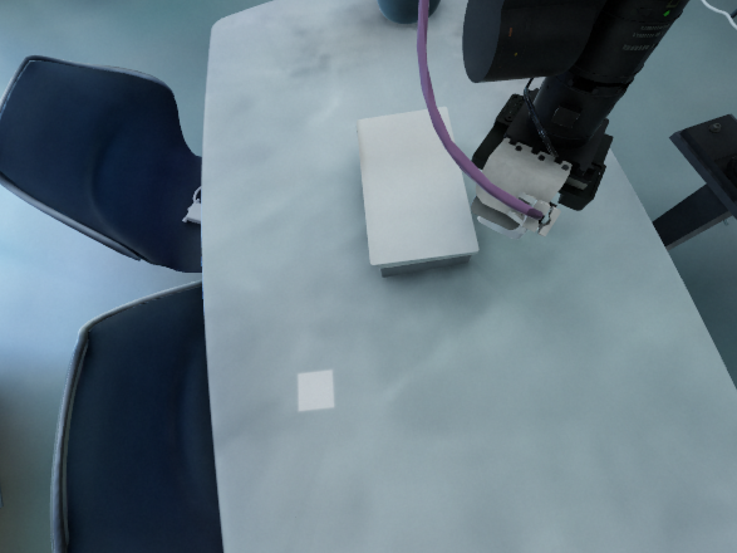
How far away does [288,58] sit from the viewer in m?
0.681

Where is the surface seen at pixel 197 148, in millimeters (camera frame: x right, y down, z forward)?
(-835, -625, 1627)

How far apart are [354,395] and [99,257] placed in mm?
1573

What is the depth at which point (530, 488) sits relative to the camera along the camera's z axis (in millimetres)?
381

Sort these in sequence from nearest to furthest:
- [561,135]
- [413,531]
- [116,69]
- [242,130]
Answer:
1. [561,135]
2. [413,531]
3. [242,130]
4. [116,69]

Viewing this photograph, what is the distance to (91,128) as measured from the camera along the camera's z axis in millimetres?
735

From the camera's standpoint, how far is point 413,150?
0.476 meters

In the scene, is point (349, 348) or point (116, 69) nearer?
point (349, 348)

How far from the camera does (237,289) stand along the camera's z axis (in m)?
0.517

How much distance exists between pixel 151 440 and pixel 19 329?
1471 mm

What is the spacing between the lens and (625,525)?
0.357 meters

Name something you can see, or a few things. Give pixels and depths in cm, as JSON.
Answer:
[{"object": "dark blue chair", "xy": [77, 166], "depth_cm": 69.7}, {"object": "rectangular box", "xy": [435, 195], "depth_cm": 44.7}]

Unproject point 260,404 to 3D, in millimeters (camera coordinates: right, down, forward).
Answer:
(-148, 176, 455)

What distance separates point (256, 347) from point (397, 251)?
250 mm

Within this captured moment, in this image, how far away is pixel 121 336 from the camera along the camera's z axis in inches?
18.03

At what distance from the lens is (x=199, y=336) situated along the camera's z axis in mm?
587

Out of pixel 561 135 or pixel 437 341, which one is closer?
pixel 561 135

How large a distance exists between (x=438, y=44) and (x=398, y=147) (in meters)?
0.331
